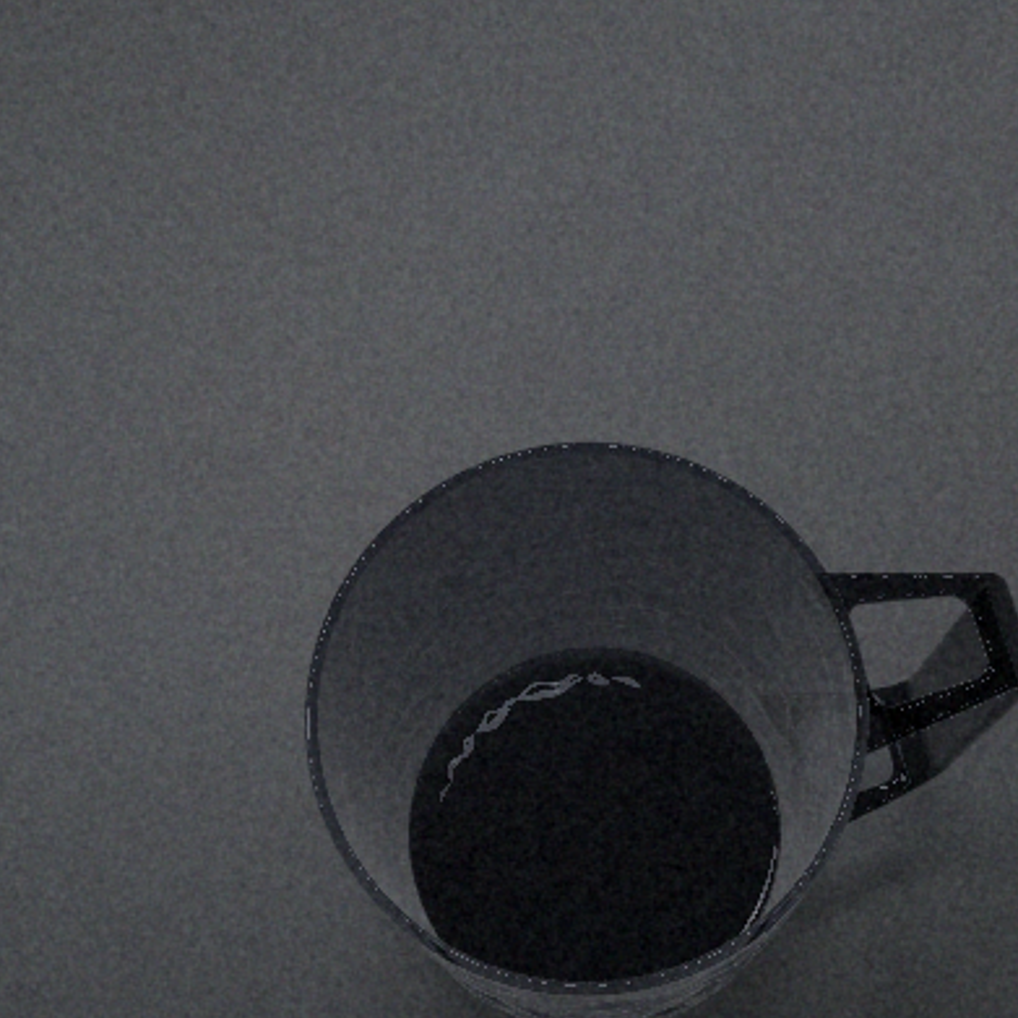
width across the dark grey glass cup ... 8.1 cm
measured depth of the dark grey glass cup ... 31.9 cm
